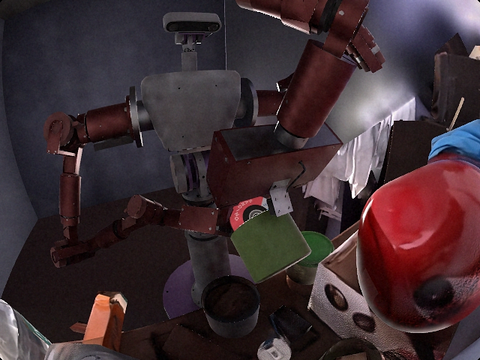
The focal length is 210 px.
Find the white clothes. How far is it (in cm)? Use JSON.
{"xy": [340, 168], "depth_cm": 84.2}
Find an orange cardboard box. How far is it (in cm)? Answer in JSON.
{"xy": [108, 337], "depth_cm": 26.8}
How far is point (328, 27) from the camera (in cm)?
12.1
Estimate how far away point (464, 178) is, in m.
0.136
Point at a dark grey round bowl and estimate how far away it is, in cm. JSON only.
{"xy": [235, 311], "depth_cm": 32.9}
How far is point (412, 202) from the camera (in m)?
0.196
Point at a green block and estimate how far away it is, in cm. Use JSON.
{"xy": [274, 241], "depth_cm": 26.8}
